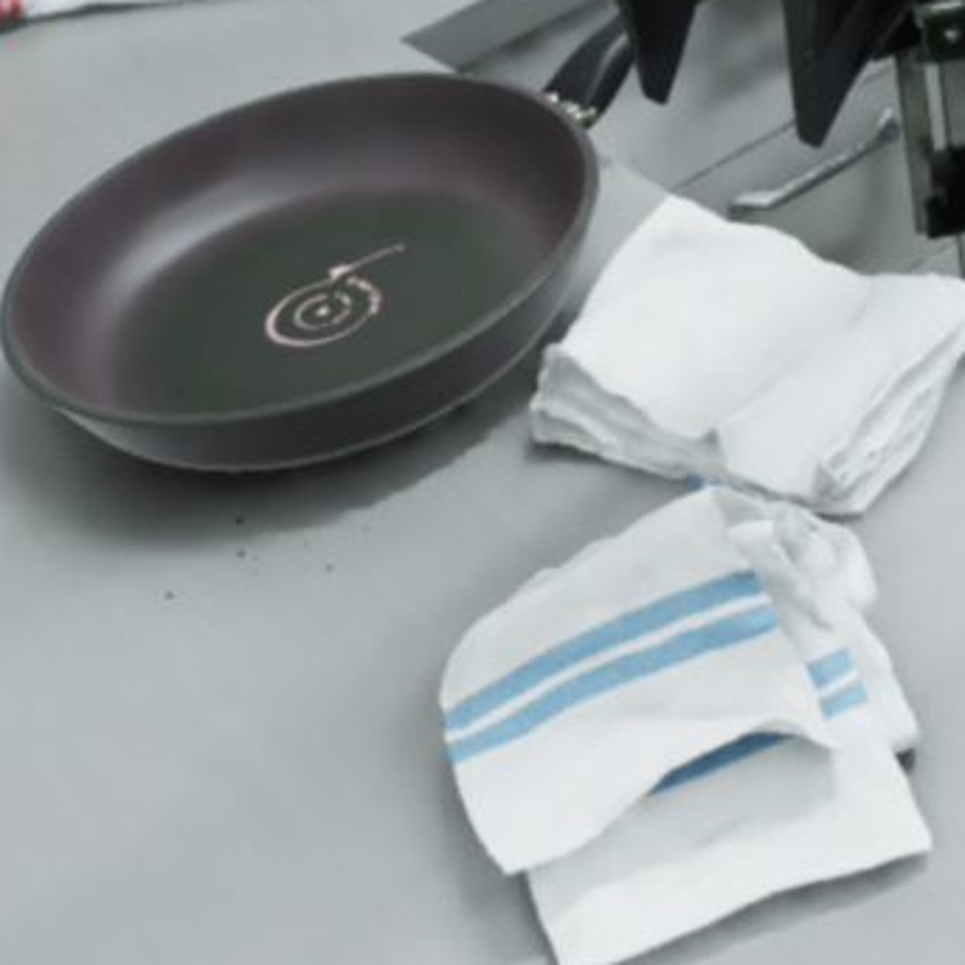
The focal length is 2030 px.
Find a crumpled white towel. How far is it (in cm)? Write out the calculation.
Location: (735, 690)
Endpoints: (461, 797), (883, 645)
Size in pixels = √((883 − 461)² + (797 − 645)²) = 449 px
True size ≈ 16.8 cm
Depth = focal length × true size / size in pixels = 2030 × 16.8 / 449 = 76.0 cm
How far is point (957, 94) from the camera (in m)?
1.05
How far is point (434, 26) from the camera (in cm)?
133.0
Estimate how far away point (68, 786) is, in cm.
82.6
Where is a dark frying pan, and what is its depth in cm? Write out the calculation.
Location: (277, 305)
Endpoints: (2, 350), (595, 202)
Size in pixels = √((595 − 2)² + (350 − 202)²) = 611 px
True size ≈ 30.6 cm
Depth = focal length × true size / size in pixels = 2030 × 30.6 / 611 = 101.7 cm
